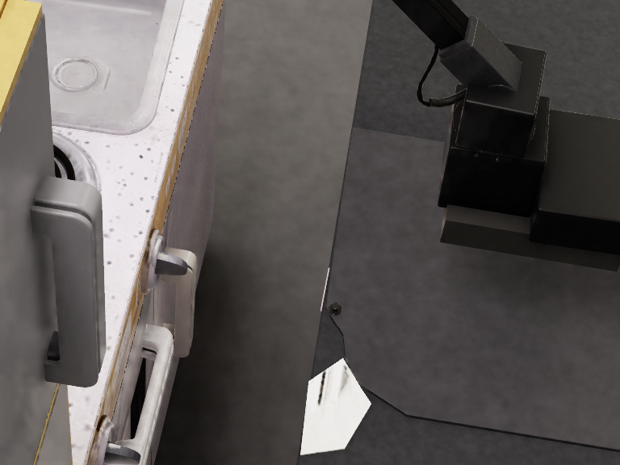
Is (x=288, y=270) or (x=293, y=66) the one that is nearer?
(x=288, y=270)

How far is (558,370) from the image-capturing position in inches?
45.18

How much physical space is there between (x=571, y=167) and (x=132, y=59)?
48.9cm

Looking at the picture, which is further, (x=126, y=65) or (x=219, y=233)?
(x=219, y=233)

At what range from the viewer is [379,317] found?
3.818 ft

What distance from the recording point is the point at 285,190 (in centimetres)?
190.6

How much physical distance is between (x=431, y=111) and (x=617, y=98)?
173 millimetres

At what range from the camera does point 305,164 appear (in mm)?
1936

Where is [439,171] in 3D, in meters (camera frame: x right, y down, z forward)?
(0.110, -0.052, 1.265)

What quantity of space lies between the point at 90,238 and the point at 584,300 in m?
0.577

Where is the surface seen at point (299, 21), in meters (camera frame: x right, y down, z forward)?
(-0.014, -0.297, 2.103)

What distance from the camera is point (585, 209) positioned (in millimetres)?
1080

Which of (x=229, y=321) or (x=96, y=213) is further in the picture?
(x=229, y=321)

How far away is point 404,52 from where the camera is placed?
4.450 feet

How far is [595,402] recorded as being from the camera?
113.2cm

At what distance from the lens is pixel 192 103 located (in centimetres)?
138.9

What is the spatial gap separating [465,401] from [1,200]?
55.5cm

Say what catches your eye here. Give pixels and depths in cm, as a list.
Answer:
- oven knob (159, 264): 123.6 cm
